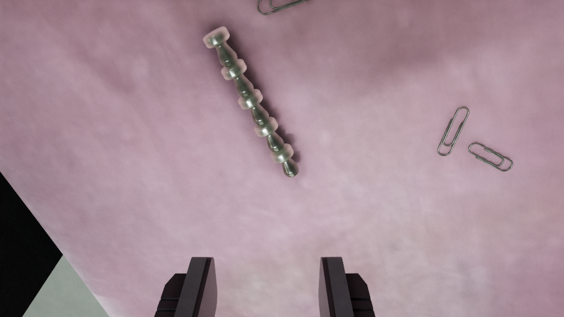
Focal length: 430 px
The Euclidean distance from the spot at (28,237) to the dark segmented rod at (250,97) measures 12.5in.
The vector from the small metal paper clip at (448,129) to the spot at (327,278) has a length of 4.8in.
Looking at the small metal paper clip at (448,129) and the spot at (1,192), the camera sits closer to the small metal paper clip at (448,129).
